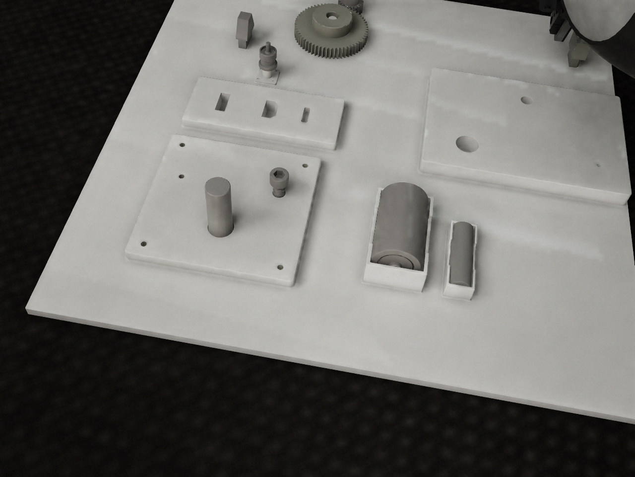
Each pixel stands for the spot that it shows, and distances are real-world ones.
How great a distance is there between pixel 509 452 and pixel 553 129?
25.4cm

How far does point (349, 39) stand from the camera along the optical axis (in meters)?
0.607

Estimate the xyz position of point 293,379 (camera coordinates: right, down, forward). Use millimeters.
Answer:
(-14, 85, 437)

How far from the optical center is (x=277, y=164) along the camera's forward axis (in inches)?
20.48

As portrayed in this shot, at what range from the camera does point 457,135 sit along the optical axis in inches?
21.33

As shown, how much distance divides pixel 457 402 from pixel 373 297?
83mm

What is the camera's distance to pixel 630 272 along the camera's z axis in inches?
19.37

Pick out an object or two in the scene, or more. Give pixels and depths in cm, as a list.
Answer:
- gray short peg (244, 19): 58.9 cm
- gray cylinder peg (214, 187): 45.0 cm
- small gray bolt (281, 177): 49.4 cm
- thick gray cylinder (397, 212): 46.9 cm
- large gray gear (349, 39): 60.7 cm
- gray stepped cylinder (267, 49): 56.4 cm

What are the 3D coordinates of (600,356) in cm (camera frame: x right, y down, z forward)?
(17.5, 7.3, 45.1)

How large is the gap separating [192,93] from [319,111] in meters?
0.102

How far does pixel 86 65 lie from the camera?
23.34 inches

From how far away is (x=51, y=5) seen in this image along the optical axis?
0.637 meters

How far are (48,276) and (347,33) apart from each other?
0.313 meters

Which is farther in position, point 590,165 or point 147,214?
point 590,165

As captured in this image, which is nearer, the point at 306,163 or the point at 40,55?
the point at 306,163

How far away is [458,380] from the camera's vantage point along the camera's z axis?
43.6 centimetres

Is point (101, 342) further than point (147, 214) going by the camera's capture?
No

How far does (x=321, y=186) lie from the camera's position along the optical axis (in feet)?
1.710
